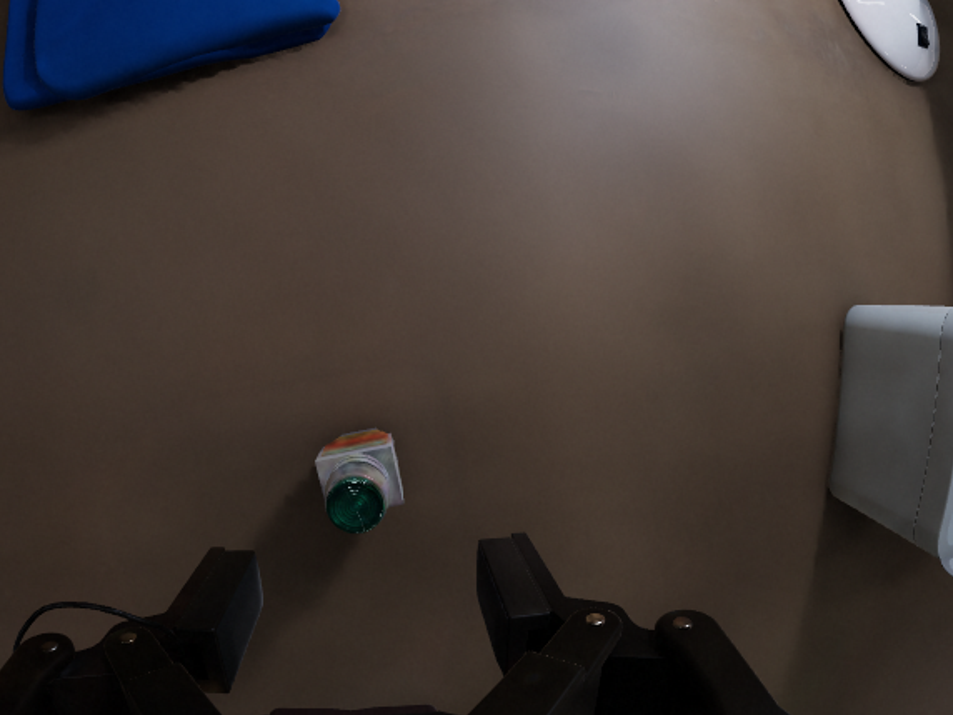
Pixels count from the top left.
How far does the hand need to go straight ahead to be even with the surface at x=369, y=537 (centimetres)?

13cm.

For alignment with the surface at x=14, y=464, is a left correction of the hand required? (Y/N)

Y.

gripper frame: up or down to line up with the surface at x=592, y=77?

Up.

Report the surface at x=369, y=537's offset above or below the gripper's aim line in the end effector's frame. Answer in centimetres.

Down: 5cm.

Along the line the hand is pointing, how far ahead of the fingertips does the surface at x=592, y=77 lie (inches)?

5in.

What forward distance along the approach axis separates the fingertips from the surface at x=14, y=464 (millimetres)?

130mm.

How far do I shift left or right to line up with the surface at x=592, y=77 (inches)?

Right: 5in.

